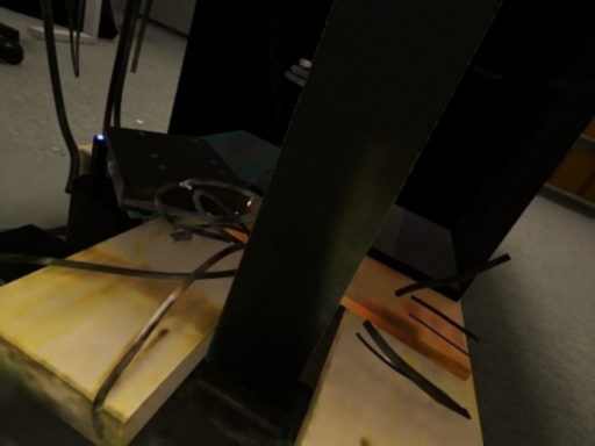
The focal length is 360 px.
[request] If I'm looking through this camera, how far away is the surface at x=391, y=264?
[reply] Approximately 502mm.
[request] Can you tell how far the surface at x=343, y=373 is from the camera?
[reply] Approximately 303mm.
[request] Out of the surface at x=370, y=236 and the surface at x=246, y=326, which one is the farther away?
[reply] The surface at x=246, y=326.
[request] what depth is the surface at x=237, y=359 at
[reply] Approximately 293mm.
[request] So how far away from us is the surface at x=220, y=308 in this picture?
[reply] Approximately 315mm.
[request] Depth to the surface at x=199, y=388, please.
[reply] Approximately 286mm.
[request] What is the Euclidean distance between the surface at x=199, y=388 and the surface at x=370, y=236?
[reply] Approximately 185mm.
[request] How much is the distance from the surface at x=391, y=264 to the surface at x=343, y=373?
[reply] Approximately 230mm.
